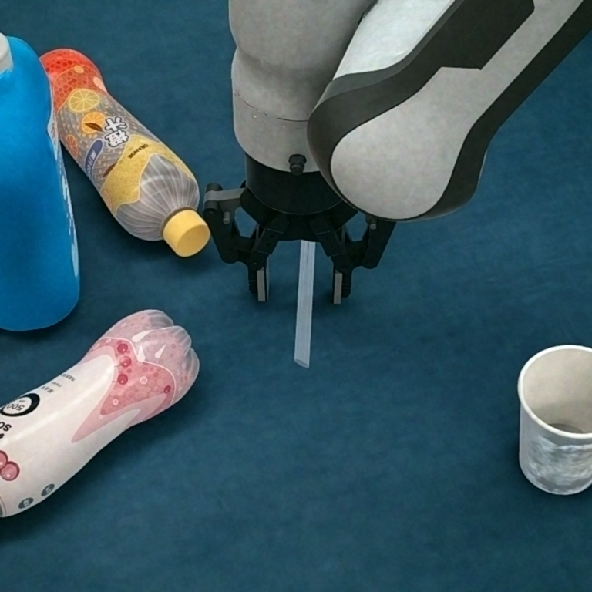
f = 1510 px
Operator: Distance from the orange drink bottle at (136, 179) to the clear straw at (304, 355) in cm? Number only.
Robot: 18.5
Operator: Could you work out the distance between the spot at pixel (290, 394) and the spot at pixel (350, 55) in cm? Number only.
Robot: 30.7
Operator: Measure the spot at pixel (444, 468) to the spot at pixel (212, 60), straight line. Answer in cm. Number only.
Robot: 45.5
